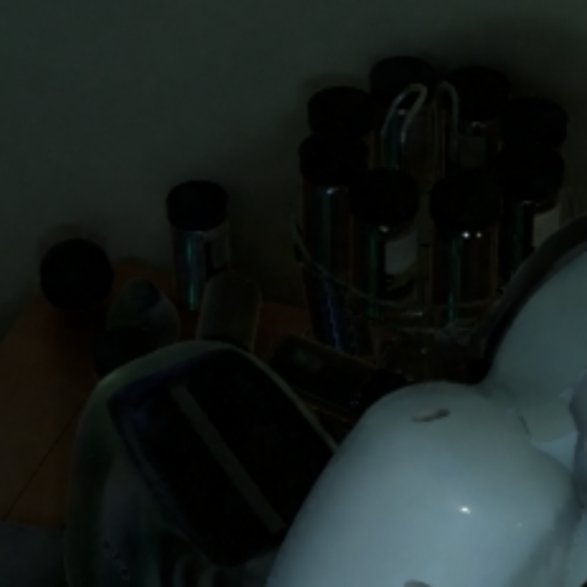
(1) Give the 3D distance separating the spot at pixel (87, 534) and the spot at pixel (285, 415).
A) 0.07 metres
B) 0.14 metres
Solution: B
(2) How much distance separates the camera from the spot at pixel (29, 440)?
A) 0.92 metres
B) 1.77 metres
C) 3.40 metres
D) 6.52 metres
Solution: B
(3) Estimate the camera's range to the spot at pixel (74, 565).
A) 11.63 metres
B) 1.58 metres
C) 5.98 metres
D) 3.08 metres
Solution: B
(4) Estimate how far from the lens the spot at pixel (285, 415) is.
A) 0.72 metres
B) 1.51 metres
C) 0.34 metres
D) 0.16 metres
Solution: B
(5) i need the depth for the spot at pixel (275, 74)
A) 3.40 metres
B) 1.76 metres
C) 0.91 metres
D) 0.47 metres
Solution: B
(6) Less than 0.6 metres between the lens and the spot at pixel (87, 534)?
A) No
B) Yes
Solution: A
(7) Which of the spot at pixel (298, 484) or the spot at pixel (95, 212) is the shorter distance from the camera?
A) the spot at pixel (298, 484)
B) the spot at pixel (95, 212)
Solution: A
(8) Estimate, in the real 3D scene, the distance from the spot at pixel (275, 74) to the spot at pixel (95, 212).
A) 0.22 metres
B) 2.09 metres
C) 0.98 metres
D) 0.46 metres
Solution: A
